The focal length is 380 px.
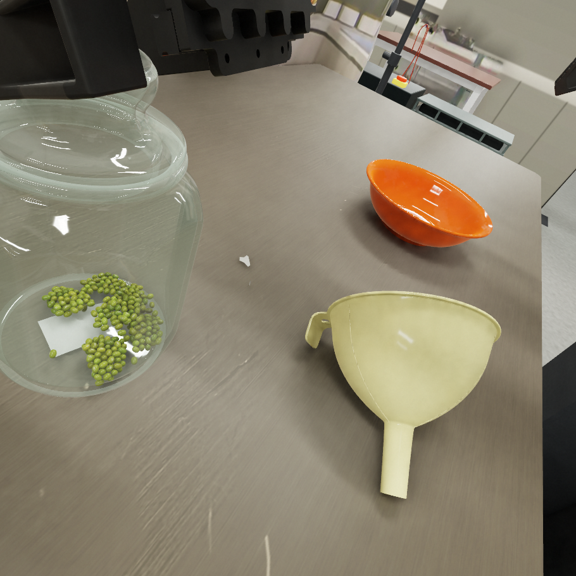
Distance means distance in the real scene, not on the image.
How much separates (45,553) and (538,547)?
292mm

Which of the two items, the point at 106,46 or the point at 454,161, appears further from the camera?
the point at 454,161

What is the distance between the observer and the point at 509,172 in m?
0.941

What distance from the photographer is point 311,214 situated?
0.477 m

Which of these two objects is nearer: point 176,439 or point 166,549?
point 166,549

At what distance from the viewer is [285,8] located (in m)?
0.123

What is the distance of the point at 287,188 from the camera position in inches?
19.85

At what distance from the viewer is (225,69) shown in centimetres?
10.6

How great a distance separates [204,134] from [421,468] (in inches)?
19.13

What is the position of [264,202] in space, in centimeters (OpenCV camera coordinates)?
(-2.8, -10.4, 46.0)

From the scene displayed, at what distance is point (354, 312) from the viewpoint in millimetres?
256

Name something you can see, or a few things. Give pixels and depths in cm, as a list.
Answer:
- orange red bowl [430,199]: 56.5 cm
- funnel [390,359]: 23.7 cm
- clear glass jar [93,318]: 17.6 cm

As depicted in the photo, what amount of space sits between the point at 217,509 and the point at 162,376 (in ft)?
0.291

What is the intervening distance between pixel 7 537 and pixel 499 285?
536 millimetres

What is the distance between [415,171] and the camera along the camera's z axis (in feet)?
1.838

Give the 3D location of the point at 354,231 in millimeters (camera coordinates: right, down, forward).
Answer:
(82, -71, 481)

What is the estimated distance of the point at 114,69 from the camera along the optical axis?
93mm

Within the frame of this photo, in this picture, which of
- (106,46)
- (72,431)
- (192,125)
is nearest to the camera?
(106,46)
